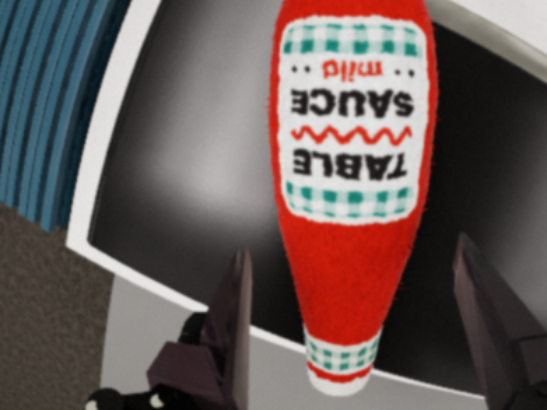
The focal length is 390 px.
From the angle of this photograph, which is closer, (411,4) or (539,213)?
(411,4)

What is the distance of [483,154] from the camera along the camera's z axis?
0.196m

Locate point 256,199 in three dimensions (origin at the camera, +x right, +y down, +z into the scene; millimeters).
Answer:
(-10, -3, 223)

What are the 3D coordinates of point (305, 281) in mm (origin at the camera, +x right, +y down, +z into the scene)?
(14, 36, 177)

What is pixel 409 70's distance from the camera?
0.432 ft

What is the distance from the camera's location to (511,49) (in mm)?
178

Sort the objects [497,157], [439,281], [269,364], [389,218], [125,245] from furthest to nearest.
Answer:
[269,364]
[125,245]
[439,281]
[497,157]
[389,218]

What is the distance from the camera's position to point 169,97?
8.55 inches

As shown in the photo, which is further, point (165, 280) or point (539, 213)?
point (165, 280)

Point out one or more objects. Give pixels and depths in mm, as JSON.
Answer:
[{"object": "ketchup", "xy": [377, 95], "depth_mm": 132}]

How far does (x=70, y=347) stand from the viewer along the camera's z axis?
59.82 inches

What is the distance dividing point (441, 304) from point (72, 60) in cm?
45.8

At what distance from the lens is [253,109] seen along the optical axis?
8.31 inches

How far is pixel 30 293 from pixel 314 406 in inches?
59.28

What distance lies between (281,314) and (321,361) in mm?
50

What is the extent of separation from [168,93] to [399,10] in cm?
14.2

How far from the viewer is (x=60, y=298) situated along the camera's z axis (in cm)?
145.4

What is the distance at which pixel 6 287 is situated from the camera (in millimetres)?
1516
